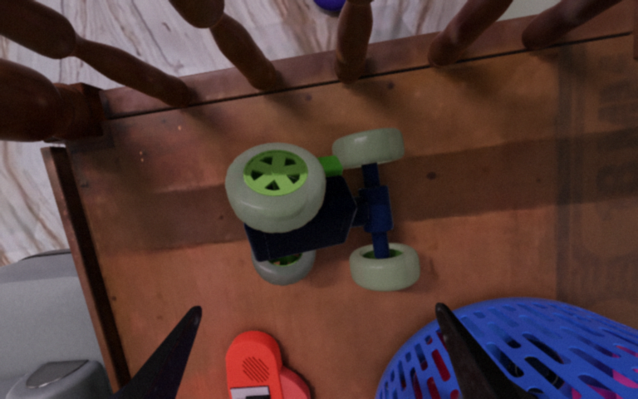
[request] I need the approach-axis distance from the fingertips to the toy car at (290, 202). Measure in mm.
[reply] 57 mm ahead.
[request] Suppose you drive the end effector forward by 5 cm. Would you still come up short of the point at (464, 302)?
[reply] Yes.
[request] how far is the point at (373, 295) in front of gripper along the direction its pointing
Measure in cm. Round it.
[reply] 11 cm along the approach axis.
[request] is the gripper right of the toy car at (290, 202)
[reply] Yes.
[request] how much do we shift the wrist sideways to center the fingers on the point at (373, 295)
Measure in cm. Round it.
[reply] 7 cm right, roughly.
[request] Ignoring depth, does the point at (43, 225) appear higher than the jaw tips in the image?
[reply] Yes.
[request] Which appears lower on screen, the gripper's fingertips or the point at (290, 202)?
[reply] In the photo, the gripper's fingertips appear lower than the point at (290, 202).
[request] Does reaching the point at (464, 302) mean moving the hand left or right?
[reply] The answer is right.
